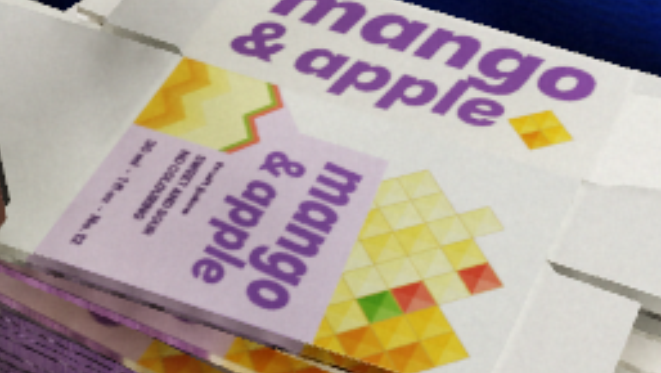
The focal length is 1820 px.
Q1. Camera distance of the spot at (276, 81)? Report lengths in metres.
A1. 0.393

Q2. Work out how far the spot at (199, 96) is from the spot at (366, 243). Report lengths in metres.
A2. 0.054

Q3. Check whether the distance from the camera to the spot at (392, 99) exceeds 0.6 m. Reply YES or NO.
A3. NO

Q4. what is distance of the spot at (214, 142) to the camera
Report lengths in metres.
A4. 0.378

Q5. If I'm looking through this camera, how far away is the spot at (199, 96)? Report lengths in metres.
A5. 0.388

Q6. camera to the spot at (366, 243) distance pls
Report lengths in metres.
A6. 0.358

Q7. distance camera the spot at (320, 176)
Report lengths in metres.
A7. 0.372

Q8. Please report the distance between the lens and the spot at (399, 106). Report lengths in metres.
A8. 0.389

